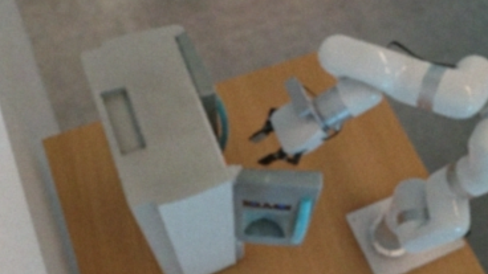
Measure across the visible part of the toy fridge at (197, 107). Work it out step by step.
Physical size ≈ 53.4 cm
Endpoints: (171, 25), (243, 245)
Size in pixels = √((243 - 171)² + (245 - 25)²) = 231 px
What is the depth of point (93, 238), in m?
1.557
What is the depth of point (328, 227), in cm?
164.0
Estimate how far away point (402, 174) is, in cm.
173.4
